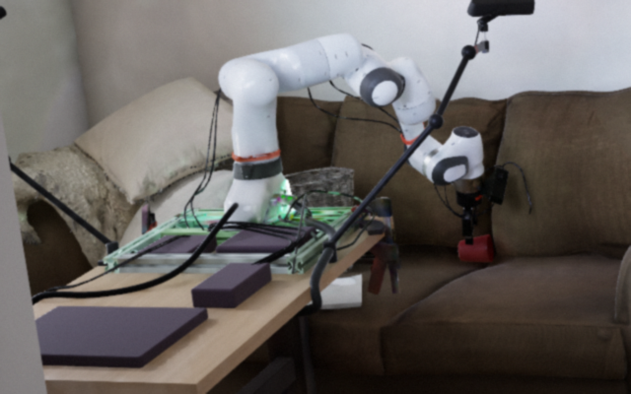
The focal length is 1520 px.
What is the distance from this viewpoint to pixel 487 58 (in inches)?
182.37

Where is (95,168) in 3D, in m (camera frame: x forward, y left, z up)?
(4.663, 0.675, 0.086)

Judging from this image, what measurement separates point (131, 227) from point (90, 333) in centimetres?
143.0

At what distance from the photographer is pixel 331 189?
4226mm

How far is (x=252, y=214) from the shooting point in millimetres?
3662

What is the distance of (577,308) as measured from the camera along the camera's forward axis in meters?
3.73

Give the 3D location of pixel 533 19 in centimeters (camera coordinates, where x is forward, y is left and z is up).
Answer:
(453.6, -65.0, 53.0)

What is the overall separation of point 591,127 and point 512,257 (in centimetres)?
43.8

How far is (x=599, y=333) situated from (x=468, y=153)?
0.70 m

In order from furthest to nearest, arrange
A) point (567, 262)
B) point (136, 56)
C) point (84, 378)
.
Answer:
point (136, 56)
point (567, 262)
point (84, 378)

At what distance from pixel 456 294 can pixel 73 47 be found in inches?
75.51

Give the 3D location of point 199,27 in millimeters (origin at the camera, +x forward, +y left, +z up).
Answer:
(5044, 384, 563)

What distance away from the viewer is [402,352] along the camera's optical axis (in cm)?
385.0

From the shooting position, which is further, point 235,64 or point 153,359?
point 235,64

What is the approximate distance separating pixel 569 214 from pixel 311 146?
89.7 centimetres

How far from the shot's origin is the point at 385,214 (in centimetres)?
368.7

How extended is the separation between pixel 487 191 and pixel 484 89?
605 mm

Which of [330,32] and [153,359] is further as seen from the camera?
[330,32]

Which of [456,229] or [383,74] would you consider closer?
[383,74]

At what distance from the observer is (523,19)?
455.0cm

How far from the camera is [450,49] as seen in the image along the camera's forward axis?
4.68 m

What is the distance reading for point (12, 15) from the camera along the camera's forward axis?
4.97 m

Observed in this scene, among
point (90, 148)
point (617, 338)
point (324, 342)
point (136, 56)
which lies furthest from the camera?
point (136, 56)
